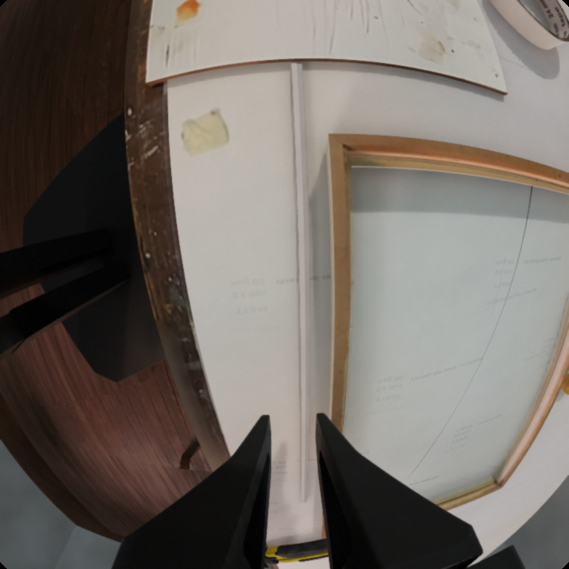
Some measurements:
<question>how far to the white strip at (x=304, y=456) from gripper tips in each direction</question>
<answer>Right 0.4 inches, then down 3.0 inches, then forward 1.6 inches.</answer>
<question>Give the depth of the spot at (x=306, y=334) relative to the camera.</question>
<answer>Roughly 5.3 inches.</answer>
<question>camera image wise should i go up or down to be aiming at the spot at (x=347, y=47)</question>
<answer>Up.</answer>
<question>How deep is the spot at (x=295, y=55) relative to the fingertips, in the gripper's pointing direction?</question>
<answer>Roughly 1.7 inches.</answer>
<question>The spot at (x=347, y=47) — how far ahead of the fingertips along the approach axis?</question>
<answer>Roughly 1.7 inches.</answer>
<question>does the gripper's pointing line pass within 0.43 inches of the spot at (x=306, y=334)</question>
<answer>No.</answer>
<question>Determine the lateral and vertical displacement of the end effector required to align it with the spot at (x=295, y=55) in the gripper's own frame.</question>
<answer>Right 0.1 inches, then up 6.2 inches.</answer>
